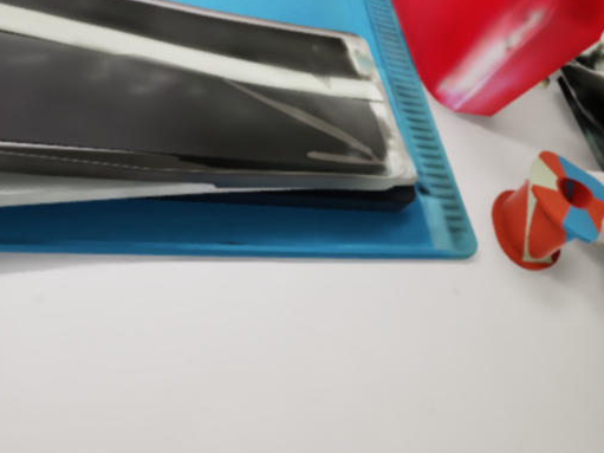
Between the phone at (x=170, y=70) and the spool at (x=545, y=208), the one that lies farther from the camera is the spool.
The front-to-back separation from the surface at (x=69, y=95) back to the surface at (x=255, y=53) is 1.4 in.
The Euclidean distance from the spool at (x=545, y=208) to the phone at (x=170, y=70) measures 6.3 in.
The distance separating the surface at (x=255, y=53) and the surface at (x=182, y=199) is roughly 2.7 in.
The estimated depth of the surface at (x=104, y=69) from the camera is 5.0 in.
